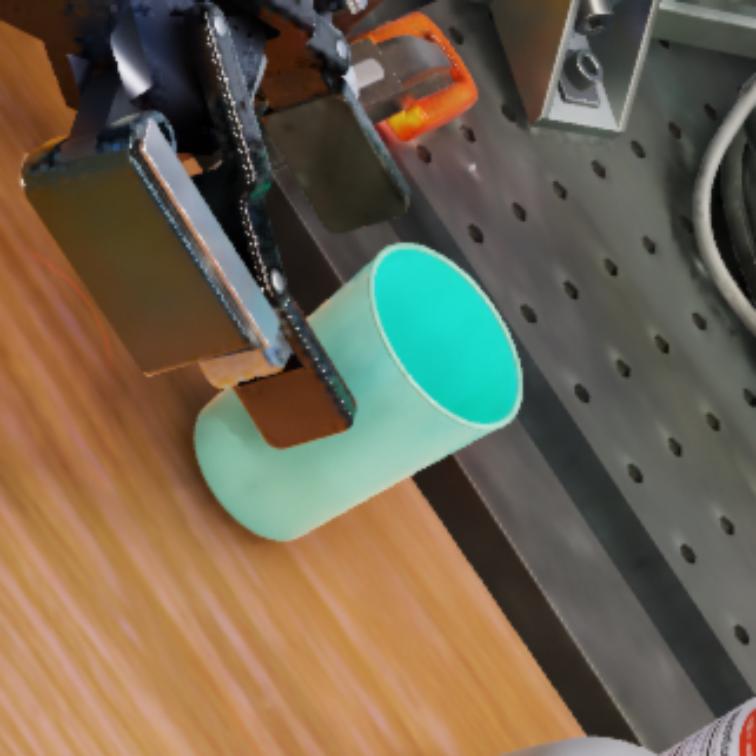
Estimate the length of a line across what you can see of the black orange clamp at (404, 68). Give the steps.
Actual span ~ 3.0 cm
Edges: (383, 26), (435, 129)
Apparent span = sqrt((435 - 383)**2 + (129 - 26)**2) = 115 px
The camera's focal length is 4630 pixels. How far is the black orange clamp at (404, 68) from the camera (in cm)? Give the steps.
Depth = focal length * actual span / apparent span = 4630 * 3.0 / 115 = 120.8 cm
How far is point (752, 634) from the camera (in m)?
1.220
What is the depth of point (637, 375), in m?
1.243
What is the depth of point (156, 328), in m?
0.987
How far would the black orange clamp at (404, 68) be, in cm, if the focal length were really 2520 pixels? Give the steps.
Depth = focal length * actual span / apparent span = 2520 * 3.0 / 115 = 65.7 cm
